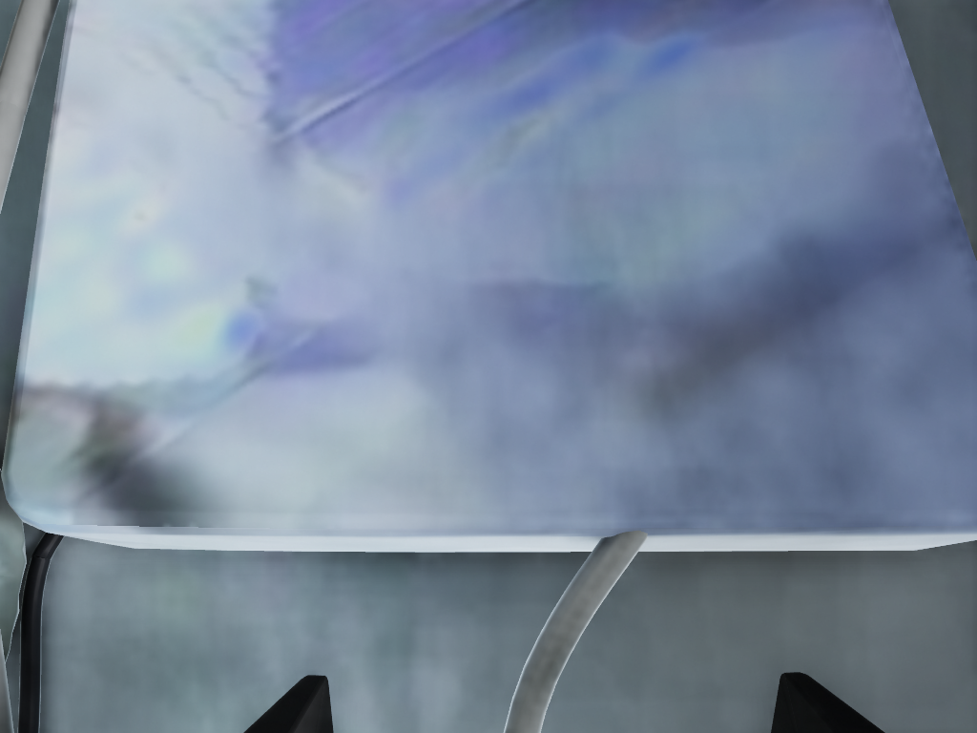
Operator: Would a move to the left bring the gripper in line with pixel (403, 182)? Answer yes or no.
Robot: Yes.
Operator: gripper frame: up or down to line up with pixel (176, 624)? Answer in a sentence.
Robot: Shift down.
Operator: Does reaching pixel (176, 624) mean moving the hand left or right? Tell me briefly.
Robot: Left, I think.
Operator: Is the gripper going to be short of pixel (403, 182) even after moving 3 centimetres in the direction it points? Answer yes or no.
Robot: Yes.
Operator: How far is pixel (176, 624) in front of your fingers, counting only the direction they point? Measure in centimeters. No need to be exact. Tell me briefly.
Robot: Around 3 centimetres forward.
